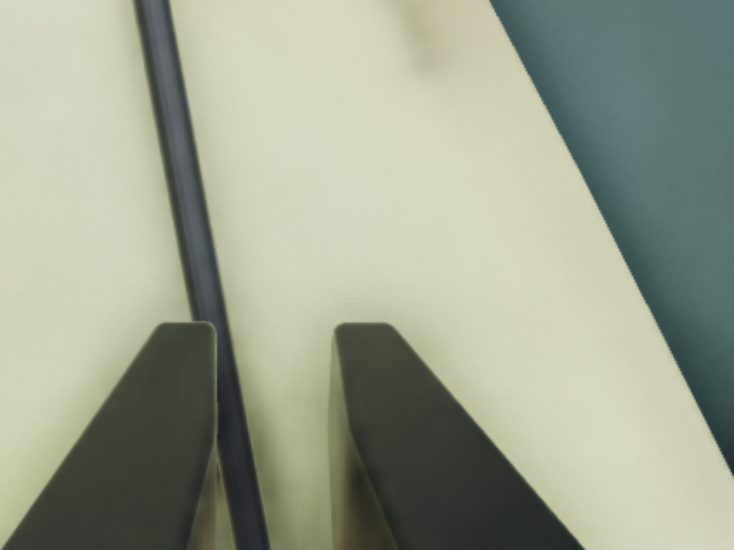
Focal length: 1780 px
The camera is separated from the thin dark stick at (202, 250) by thirteen centimetres.
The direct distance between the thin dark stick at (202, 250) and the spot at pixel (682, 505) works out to four centimetres.
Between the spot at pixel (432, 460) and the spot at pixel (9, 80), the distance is five centimetres.
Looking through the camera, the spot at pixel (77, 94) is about thirteen centimetres away.
